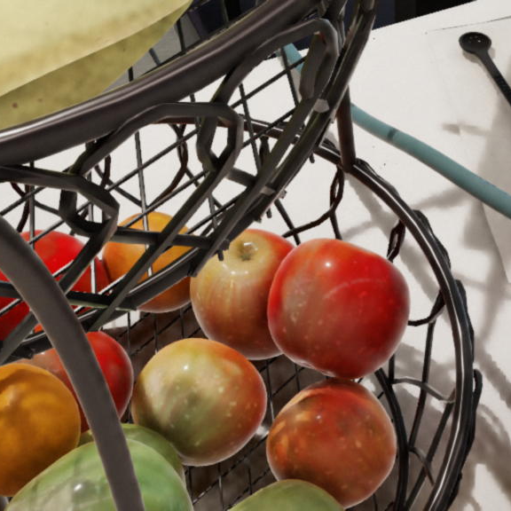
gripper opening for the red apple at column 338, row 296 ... 6.4 cm
